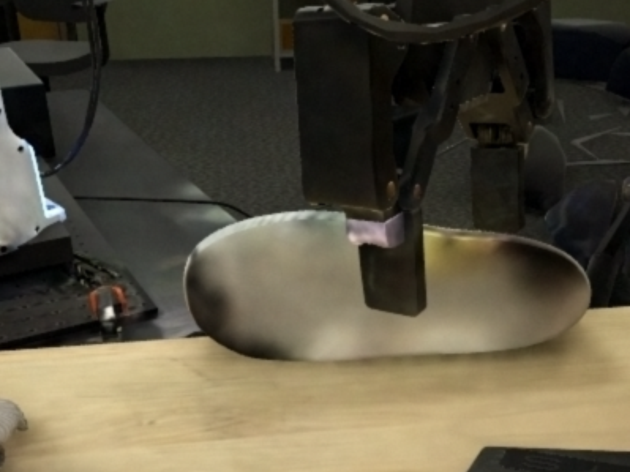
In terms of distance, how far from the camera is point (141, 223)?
1020 mm

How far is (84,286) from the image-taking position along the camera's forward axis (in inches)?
32.99

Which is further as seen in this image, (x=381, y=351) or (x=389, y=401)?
(x=381, y=351)

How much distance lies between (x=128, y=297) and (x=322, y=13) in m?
0.617

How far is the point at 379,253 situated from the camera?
11.00 inches

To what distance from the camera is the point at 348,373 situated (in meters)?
0.479

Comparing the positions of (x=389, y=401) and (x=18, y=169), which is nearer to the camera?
(x=389, y=401)

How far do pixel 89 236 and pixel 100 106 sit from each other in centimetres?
66.3

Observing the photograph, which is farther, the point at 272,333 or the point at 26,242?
the point at 26,242

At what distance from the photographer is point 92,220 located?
103.3 cm

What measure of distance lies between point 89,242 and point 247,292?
0.498 m

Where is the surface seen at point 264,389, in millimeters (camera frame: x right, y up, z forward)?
(-28, -86, 467)

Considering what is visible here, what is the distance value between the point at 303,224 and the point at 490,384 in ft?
0.454

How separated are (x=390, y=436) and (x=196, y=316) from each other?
5.69 inches

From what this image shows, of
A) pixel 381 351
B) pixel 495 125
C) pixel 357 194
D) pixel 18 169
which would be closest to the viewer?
pixel 357 194

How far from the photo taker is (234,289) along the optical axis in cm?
49.2

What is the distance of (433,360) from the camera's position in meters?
0.489

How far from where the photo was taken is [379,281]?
28.3 centimetres

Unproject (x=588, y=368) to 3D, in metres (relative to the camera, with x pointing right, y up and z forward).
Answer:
(0.159, -0.077, 0.475)

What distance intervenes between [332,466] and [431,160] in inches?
7.66

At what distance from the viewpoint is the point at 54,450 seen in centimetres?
42.3

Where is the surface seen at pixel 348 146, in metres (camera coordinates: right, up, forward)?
(0.010, 0.026, 0.242)

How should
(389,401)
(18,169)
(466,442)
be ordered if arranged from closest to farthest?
(466,442) → (389,401) → (18,169)
